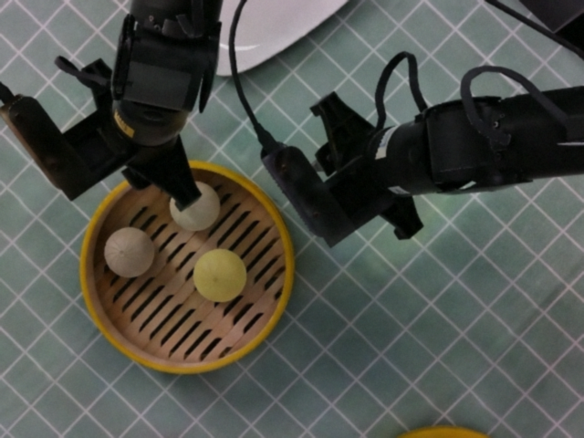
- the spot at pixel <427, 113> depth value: 527 mm
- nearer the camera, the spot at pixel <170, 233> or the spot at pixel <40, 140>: the spot at pixel <40, 140>
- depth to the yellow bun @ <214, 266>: 782 mm
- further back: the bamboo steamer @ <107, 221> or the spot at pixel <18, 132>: the bamboo steamer @ <107, 221>
